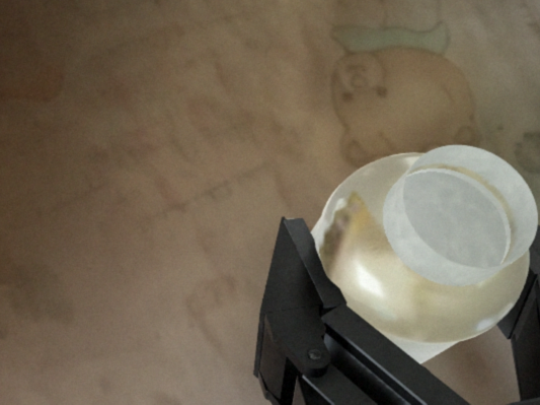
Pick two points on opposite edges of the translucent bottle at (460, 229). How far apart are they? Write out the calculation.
Physical size ≈ 5.4 cm
Endpoints: (341, 290), (532, 194)
Size in pixels = sqrt((532 - 341)^2 + (290 - 194)^2) = 214 px
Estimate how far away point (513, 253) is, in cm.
17.9
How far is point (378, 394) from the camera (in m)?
0.172
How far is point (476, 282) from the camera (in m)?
0.178
